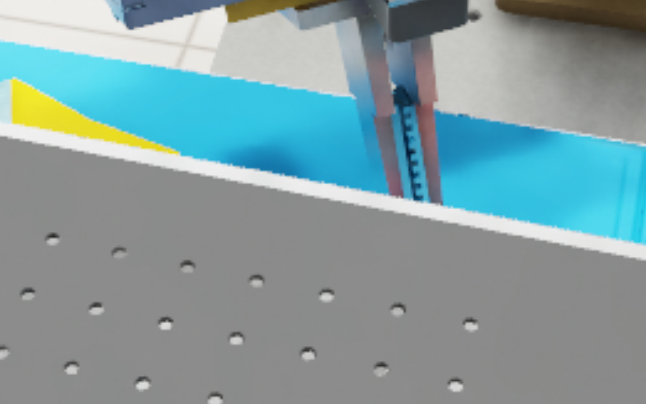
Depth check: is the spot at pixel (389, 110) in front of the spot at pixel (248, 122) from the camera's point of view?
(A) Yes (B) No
(A) Yes
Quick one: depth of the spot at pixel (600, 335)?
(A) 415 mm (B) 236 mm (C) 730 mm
(A) 415 mm
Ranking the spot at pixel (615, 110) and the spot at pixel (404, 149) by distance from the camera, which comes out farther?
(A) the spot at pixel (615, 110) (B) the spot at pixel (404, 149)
(A) the spot at pixel (615, 110)
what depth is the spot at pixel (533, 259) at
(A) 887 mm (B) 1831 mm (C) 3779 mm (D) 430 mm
(D) 430 mm
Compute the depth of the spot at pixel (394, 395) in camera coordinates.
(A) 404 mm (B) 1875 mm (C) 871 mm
(A) 404 mm
